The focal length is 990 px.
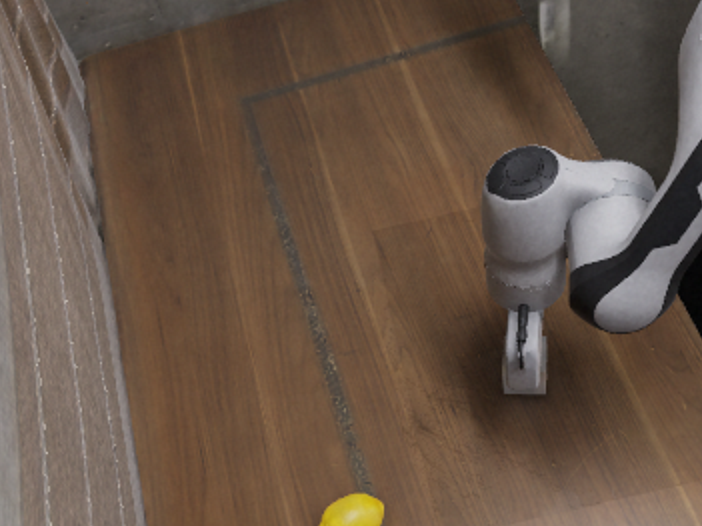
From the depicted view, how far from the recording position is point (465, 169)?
1491mm

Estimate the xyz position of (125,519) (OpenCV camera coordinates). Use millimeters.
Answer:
(-258, 293, 1118)

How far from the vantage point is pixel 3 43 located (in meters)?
1.33

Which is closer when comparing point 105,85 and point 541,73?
point 541,73

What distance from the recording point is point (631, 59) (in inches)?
81.90

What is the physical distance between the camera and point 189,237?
1.50m

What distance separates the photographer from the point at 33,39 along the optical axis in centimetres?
153.5

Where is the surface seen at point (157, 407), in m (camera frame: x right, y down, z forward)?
(-0.256, 0.192, 1.311)

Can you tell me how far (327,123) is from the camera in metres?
1.60

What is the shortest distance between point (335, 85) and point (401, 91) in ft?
0.37

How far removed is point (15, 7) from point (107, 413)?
2.029ft

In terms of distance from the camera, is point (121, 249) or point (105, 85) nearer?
point (121, 249)

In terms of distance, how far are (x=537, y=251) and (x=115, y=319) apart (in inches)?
27.44

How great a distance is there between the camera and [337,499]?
1.18m

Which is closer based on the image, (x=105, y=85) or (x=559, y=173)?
(x=559, y=173)

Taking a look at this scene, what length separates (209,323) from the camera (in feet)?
4.55

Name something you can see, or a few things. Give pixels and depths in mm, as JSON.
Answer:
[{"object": "yellow lemon", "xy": [361, 509], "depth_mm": 1107}]

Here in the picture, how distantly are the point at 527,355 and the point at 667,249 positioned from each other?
224 mm
